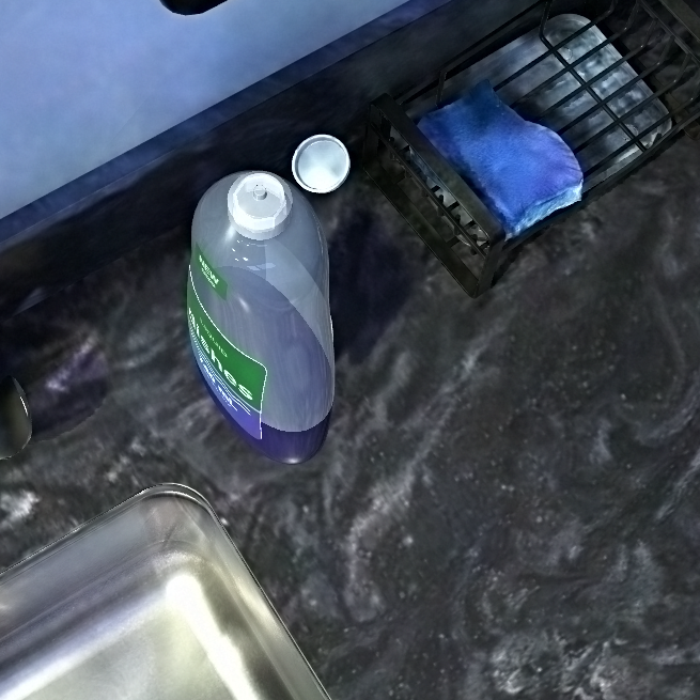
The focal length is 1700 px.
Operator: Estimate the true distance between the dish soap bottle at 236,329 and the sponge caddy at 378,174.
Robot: My estimate is 260mm.
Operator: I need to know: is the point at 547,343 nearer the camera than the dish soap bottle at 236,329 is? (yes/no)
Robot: No
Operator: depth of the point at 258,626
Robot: About 1040mm.
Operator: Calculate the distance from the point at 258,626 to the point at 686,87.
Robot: It comes to 435mm.
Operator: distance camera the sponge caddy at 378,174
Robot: It's about 1055mm away.
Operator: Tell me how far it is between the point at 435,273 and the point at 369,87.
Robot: Approximately 120mm.
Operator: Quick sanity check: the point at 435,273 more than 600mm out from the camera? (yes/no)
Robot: Yes
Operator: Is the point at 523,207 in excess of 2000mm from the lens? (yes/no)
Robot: No
